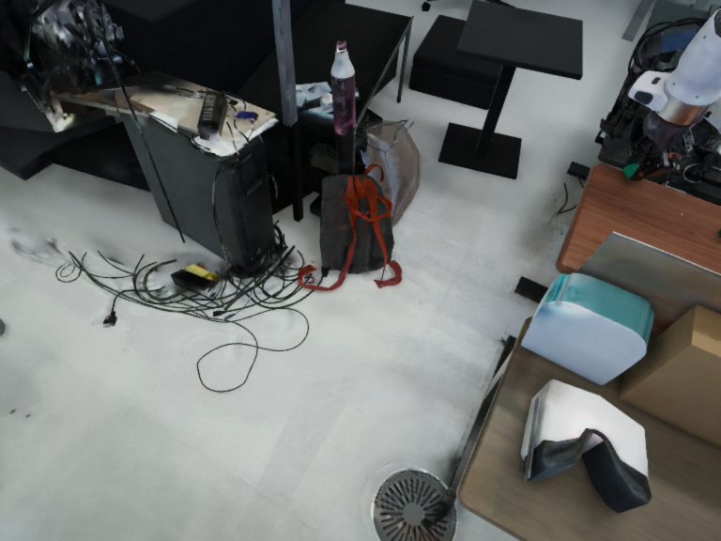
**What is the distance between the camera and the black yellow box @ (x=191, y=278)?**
The black yellow box @ (x=191, y=278) is at a depth of 1621 mm.

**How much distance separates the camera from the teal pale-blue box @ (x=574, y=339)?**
The distance from the camera to the teal pale-blue box @ (x=574, y=339) comes out to 829 mm.

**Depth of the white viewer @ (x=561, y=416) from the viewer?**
Along the camera's viewing axis, the white viewer @ (x=561, y=416) is 744 mm out.

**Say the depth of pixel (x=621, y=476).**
Pixel (x=621, y=476) sits 691 mm from the camera.

